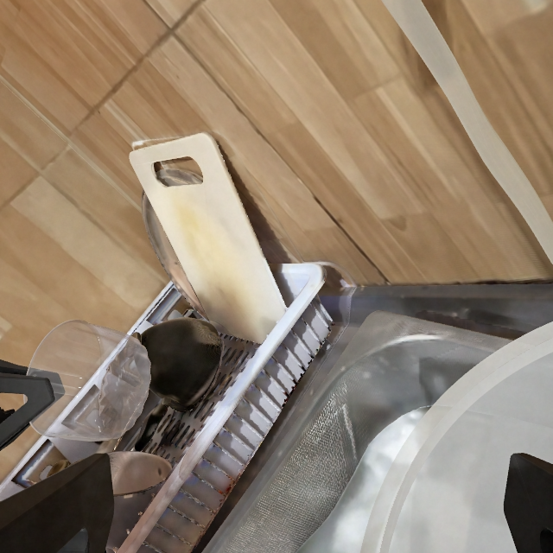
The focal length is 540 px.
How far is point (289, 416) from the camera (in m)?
0.620
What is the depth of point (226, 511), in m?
0.581
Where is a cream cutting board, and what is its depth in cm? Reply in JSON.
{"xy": [232, 303], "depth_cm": 72.7}
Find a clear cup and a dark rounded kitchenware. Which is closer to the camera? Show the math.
Clear cup: pixel (108, 370), depth ≈ 34.1 cm
Dark rounded kitchenware: pixel (177, 342), depth ≈ 70.6 cm
Compare the depths: 34.1 < 70.6
Answer: clear cup
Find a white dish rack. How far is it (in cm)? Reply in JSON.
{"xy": [202, 465], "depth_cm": 53.9}
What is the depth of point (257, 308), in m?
0.683
